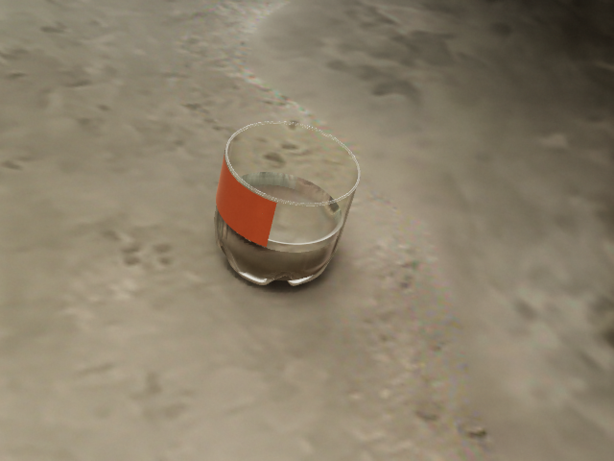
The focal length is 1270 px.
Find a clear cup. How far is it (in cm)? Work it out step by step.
Location: (304, 216)
Edge pixels: (253, 283), (305, 124)
Apparent size = √((305 − 253)² + (283 − 124)²) = 167 px
Physical size ≈ 7.5 cm
Distance = focal length × physical size ÷ apparent size = 1270 × 7.5 ÷ 167 = 57.0 cm
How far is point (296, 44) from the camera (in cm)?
73.0
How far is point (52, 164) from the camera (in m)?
0.60
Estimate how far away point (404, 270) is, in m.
0.59
